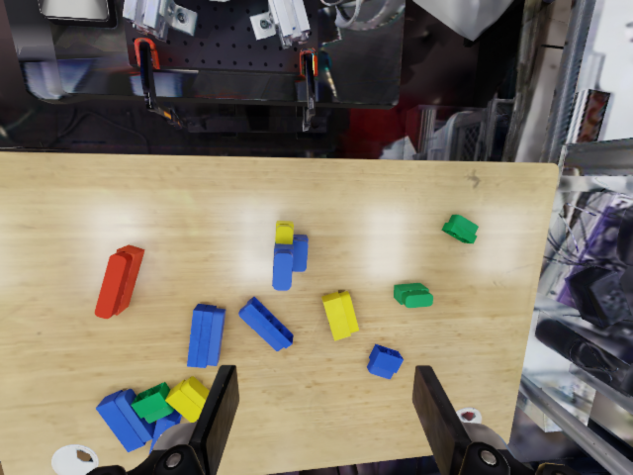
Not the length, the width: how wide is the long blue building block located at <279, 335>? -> 5 cm
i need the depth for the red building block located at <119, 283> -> 48 cm
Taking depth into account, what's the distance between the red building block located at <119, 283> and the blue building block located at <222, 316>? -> 19 cm
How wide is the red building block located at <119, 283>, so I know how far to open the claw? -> 6 cm
